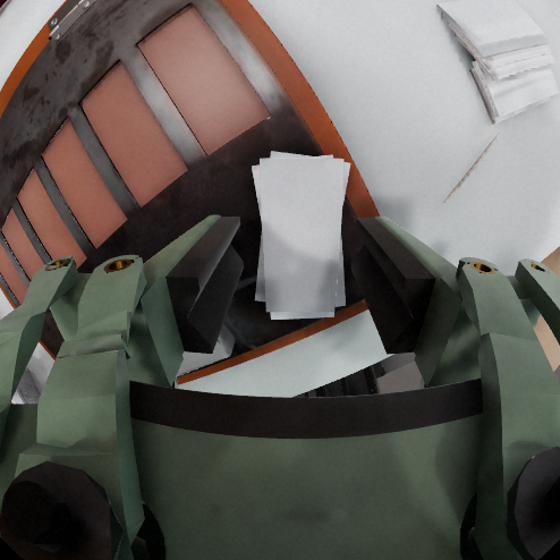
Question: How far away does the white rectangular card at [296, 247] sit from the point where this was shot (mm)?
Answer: 121 mm

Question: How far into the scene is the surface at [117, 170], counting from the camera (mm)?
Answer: 116 mm

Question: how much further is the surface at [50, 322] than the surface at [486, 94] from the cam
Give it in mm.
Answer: 76 mm

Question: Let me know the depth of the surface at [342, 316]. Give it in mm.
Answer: 152 mm

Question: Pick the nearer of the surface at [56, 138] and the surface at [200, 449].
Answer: the surface at [200, 449]

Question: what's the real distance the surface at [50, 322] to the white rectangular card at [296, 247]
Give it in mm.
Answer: 216 mm

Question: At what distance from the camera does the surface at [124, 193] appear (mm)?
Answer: 121 mm

